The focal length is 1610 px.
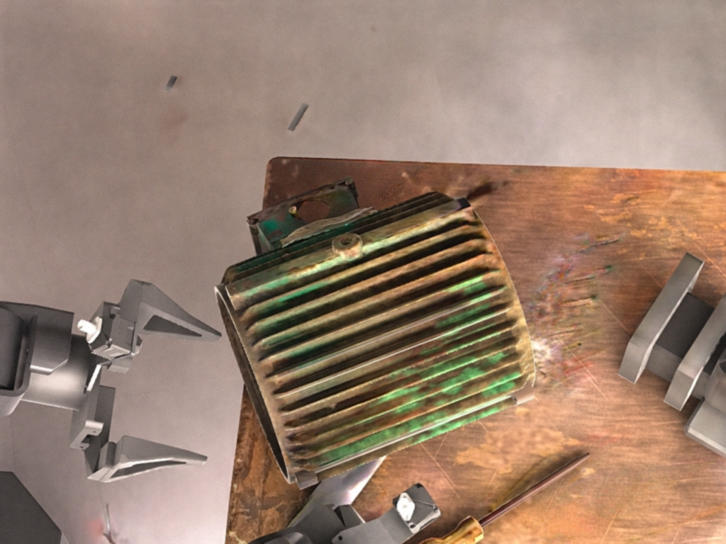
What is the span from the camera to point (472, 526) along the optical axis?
4.253 feet

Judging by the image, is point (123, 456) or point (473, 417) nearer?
point (123, 456)

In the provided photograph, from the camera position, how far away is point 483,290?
1225mm

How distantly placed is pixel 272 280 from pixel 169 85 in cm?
103.6

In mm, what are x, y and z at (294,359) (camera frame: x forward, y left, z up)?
(1202, 51, -65)

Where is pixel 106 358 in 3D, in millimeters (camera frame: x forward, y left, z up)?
(1161, 185, -62)

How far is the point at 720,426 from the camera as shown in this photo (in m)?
1.334

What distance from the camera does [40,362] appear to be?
118.9 cm

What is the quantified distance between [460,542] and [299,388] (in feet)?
0.684

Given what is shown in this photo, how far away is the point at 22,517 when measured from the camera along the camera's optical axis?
169.6 centimetres

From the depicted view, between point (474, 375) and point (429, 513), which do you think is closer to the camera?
point (429, 513)

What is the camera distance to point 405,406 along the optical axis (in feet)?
4.042

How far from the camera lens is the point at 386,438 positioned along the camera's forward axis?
1.236 m

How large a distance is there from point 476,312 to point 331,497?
0.217 m

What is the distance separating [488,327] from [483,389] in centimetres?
5.0

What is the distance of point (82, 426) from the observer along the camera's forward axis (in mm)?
1197

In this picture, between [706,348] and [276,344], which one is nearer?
[276,344]
